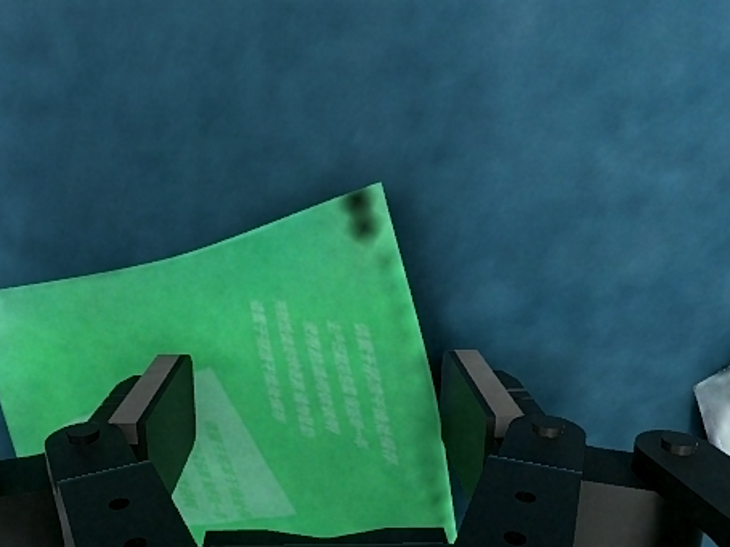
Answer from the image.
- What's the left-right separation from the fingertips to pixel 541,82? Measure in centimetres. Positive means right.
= +5
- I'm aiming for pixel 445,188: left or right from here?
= right
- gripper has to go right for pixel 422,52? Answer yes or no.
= yes
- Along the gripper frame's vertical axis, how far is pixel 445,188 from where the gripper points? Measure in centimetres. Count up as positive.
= +5
